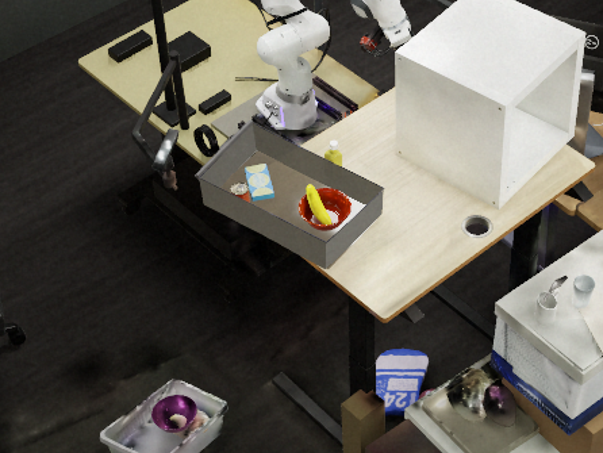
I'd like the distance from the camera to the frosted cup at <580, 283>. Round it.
14 feet

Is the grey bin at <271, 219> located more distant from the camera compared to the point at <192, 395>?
no

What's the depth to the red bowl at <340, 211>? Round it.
15 feet

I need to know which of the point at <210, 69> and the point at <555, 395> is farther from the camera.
the point at <210, 69>

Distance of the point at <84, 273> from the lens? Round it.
19 feet

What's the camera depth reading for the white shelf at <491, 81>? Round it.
14 feet

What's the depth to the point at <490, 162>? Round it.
14 feet

